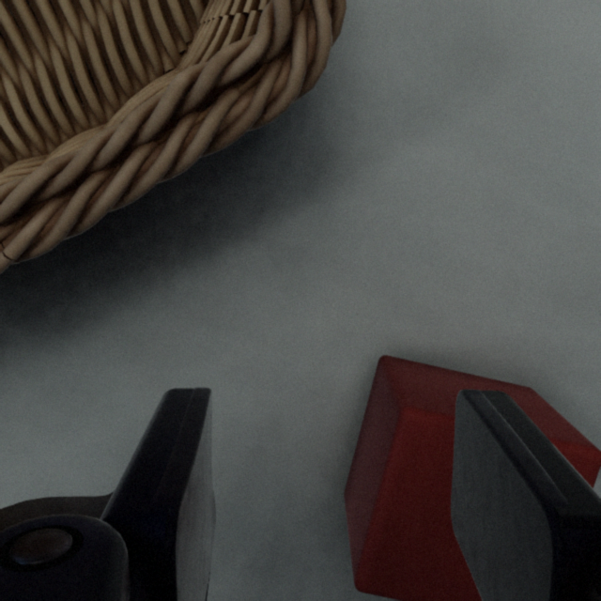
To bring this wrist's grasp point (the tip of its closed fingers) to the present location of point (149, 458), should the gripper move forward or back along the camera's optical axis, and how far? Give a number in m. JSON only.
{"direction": "back", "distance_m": 0.027}

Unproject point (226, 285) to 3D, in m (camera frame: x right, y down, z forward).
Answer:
(-0.023, -0.005, 0.191)

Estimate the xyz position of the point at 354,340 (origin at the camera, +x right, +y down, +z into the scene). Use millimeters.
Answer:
(17, 12, 194)

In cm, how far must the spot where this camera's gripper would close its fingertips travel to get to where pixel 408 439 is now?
5.9

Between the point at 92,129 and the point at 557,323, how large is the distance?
5.81 inches

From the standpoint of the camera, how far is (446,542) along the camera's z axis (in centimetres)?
15.2

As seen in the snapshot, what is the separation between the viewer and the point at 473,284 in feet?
0.625

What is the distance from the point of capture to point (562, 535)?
0.054 m

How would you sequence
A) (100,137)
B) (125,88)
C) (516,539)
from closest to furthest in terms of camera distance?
1. (516,539)
2. (100,137)
3. (125,88)

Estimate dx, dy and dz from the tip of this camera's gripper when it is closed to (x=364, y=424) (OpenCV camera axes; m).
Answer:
(0.014, 0.016, 0.099)

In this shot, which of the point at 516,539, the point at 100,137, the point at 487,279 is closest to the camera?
the point at 516,539

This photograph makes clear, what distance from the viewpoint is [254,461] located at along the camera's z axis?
202 millimetres

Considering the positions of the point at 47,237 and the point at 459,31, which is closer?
the point at 47,237

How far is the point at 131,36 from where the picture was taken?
0.539ft

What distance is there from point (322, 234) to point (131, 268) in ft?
0.194

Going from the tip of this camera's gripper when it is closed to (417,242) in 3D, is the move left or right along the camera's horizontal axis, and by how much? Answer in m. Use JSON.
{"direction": "right", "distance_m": 0.030}

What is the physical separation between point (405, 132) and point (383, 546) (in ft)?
0.372

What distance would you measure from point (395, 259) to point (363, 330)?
0.94 inches

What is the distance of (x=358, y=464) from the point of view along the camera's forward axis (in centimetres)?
18.7

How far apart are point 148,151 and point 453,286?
104 mm

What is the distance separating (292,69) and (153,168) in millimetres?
34

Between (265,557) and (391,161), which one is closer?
(391,161)

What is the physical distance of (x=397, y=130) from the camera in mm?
182

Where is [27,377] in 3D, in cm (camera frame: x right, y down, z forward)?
(-8.6, 2.5, 19.8)

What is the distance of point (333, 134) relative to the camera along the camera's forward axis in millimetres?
183

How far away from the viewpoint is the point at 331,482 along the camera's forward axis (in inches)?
7.99

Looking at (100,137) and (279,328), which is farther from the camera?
(279,328)
